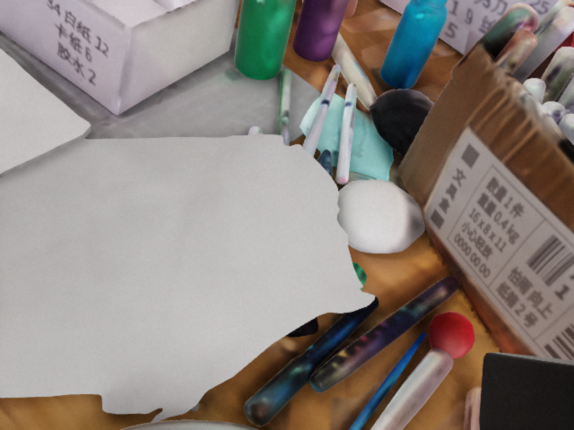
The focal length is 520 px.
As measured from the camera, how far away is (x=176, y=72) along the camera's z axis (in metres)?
0.353

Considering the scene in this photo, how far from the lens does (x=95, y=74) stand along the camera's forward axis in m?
0.325

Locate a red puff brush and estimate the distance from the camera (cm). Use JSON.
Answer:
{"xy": [414, 394], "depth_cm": 24.4}

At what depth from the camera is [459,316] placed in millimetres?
266

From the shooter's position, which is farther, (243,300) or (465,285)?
(465,285)

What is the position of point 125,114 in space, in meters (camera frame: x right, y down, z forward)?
(-0.104, -0.065, 0.337)

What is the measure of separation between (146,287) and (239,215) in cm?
6.3

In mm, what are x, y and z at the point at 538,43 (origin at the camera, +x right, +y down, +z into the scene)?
(131, -89, 272)

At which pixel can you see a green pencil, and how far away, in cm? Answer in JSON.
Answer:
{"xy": [283, 92], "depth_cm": 36.8}

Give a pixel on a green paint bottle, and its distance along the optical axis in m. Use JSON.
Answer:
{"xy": [273, 29], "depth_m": 0.348}

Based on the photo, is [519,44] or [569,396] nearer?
[569,396]

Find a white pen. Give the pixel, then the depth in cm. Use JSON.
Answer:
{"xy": [343, 151], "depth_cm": 34.4}

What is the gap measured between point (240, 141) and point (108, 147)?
3.16 inches

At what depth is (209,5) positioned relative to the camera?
338mm

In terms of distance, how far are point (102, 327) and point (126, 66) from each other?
15.3cm

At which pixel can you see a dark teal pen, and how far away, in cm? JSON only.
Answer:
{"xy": [321, 349], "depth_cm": 25.9}

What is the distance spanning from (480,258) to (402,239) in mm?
44

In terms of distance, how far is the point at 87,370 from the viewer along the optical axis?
237 millimetres

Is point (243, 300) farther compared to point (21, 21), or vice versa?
point (21, 21)

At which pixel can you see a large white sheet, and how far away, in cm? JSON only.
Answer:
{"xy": [102, 313], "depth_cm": 25.4}

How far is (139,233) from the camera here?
0.933ft

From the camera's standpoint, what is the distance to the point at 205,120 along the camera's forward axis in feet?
1.142

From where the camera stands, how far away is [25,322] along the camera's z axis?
24.3 centimetres
